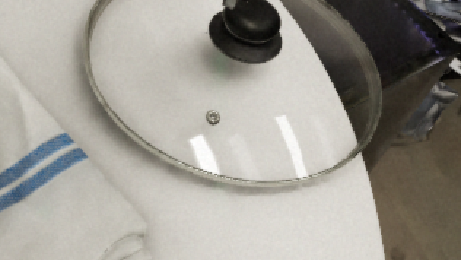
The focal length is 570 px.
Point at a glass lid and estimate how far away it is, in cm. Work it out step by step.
Pixel: (172, 63)
Edges: (83, 34), (380, 111)
Size in the image = sqrt((380 - 83)^2 + (111 - 34)^2) = 307 px
Physical size ≈ 23.7 cm
Distance = focal length * physical size / size in the image = 570 * 23.7 / 307 = 44.0 cm
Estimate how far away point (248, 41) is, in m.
0.426
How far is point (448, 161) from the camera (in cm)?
143.4
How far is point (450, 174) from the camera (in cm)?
140.5
